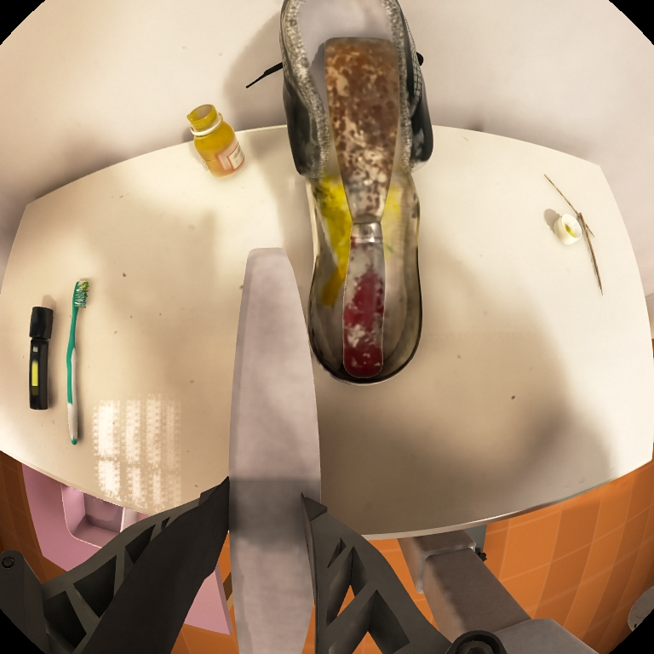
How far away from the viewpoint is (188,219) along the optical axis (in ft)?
0.878

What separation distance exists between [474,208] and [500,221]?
0.030 meters

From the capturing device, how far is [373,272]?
0.532 feet

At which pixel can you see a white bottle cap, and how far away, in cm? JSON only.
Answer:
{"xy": [572, 228], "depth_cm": 24.2}

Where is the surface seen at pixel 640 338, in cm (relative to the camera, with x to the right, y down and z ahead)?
(38.5, 1.4, 21.8)

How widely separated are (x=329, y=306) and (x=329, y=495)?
0.150 meters

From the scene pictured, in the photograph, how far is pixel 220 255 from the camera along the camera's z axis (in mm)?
257

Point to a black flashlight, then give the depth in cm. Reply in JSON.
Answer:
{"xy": [44, 318], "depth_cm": 23.5}

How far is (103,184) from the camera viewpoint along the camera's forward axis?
0.292 meters

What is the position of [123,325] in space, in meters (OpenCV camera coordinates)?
(-0.203, -0.001, 0.250)

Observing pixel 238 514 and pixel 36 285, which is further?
pixel 36 285

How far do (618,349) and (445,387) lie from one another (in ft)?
0.763

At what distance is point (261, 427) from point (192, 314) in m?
0.192

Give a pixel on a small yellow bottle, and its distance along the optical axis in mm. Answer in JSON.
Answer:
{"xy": [209, 129], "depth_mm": 210}

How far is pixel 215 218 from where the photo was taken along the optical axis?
266mm

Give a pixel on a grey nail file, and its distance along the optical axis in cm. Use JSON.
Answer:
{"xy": [272, 370], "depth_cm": 9.6}

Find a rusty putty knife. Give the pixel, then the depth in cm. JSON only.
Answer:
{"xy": [359, 100], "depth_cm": 12.7}

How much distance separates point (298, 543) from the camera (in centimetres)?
7.6

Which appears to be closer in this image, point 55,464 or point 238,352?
point 238,352

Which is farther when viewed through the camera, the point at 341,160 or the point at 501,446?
the point at 501,446

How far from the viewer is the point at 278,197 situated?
0.266 meters

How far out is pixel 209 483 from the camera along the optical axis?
0.717ft
